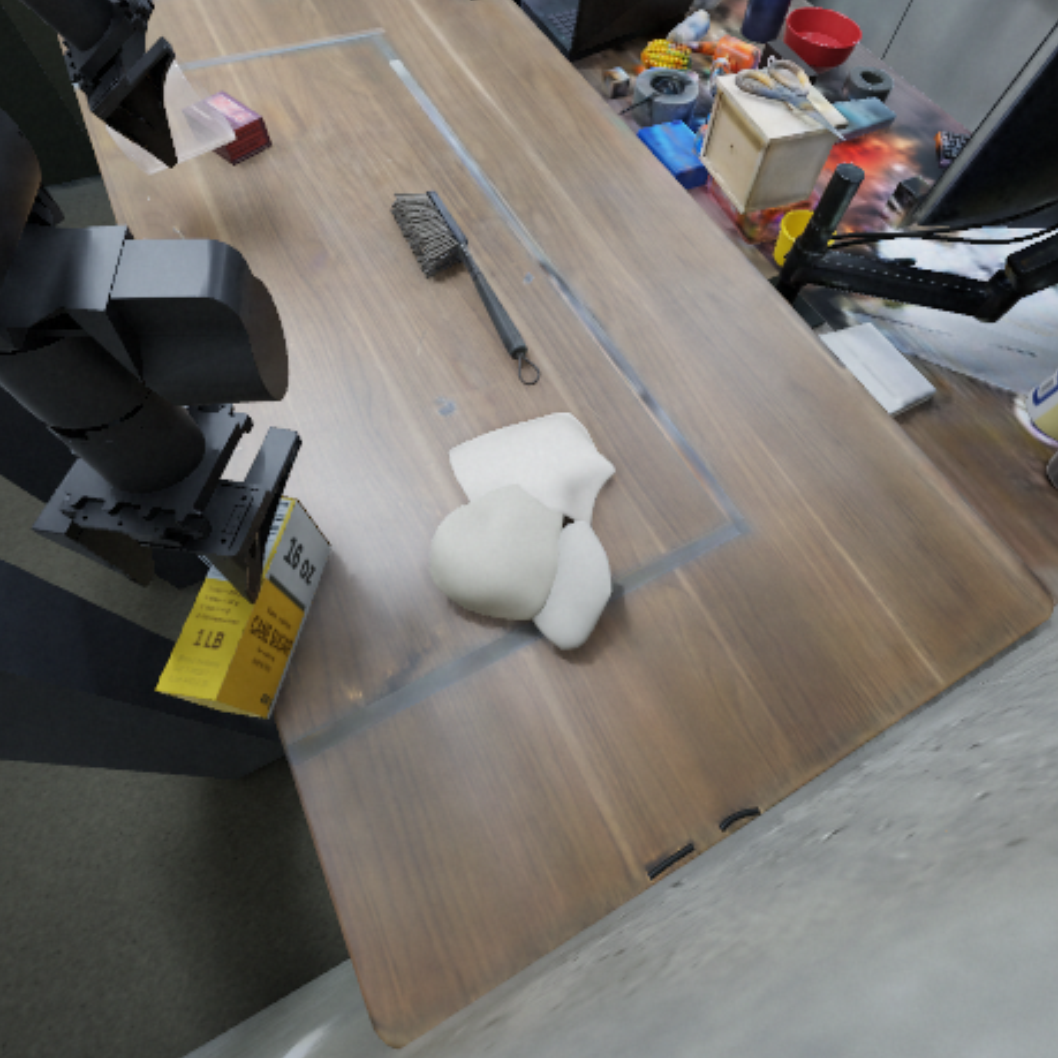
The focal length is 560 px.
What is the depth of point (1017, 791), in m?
0.27
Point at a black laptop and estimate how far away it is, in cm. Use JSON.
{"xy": [639, 1], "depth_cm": 104.6}
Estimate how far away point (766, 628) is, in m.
0.55
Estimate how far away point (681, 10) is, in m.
1.15
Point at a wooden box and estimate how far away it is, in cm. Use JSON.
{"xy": [791, 160], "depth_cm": 78.9}
